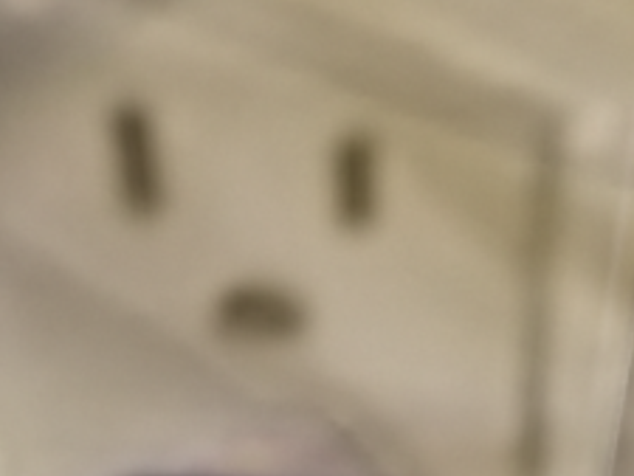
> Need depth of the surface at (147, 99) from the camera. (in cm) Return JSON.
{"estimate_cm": 10.3}
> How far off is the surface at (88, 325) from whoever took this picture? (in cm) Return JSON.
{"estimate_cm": 11.8}
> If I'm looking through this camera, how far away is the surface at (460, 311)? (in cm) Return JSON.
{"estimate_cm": 11.3}
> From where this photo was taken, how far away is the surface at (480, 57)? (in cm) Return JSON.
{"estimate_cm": 9.8}
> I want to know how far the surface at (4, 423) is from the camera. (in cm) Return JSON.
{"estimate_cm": 12.7}
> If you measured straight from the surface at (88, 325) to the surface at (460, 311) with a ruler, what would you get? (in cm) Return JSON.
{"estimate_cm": 2.4}
